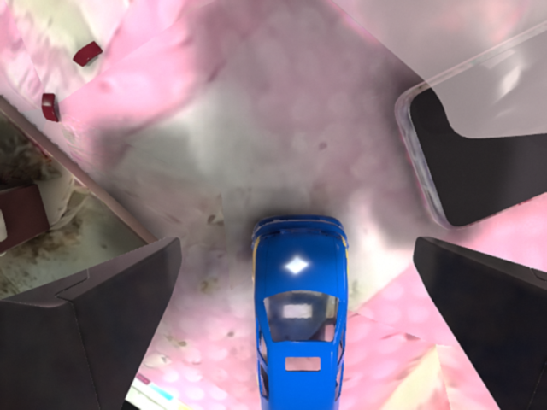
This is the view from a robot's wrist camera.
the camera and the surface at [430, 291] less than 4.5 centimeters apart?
no
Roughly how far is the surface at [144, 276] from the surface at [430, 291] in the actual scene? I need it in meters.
roughly 0.089 meters
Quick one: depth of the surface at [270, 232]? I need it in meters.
About 0.152 meters from the camera.
